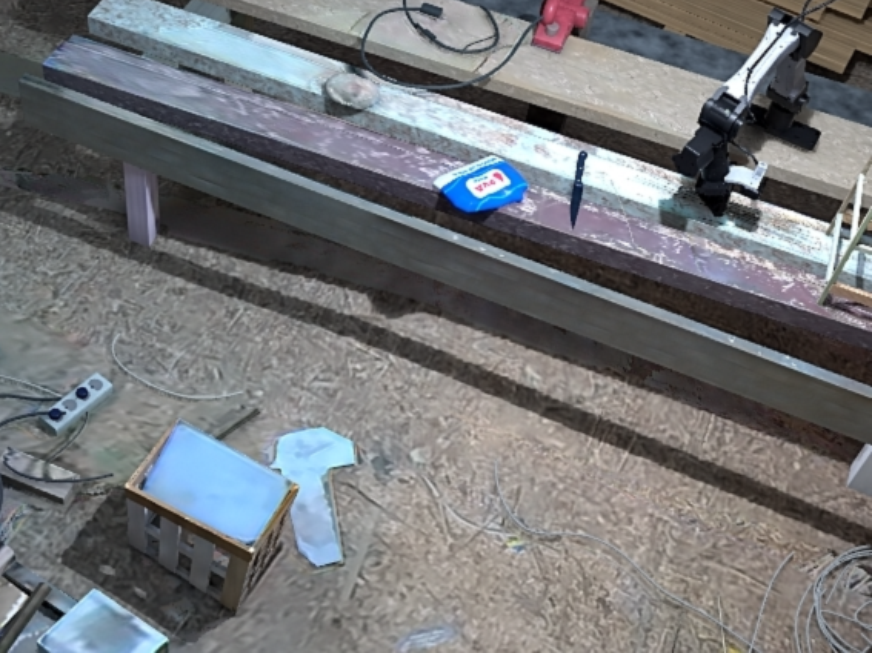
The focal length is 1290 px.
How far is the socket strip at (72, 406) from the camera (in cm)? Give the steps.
Actual size ≈ 18.2 cm
Endpoints: (45, 428), (106, 379)
Apparent size = √((106 - 45)² + (428 - 379)²) = 78 px
Depth = focal length · actual size / apparent size = 1290 · 18.2 / 78 = 301.0 cm
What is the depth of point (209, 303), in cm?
319.3
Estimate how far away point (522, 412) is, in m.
3.04
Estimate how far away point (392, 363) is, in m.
3.09
